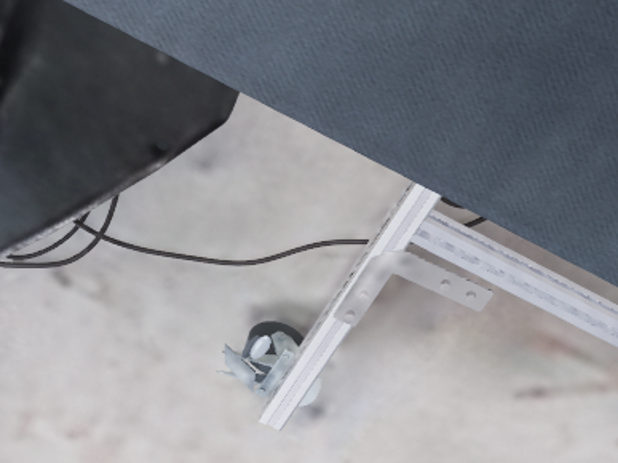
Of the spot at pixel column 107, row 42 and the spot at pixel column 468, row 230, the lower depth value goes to the spot at pixel column 107, row 42.
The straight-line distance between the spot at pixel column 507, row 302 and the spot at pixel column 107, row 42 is 2 feet.
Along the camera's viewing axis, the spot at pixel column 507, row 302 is 5 feet out.
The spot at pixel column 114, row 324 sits 5 feet from the camera.
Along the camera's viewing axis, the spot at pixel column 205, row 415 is 5 feet out.
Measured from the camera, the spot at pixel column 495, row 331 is 5 feet away.
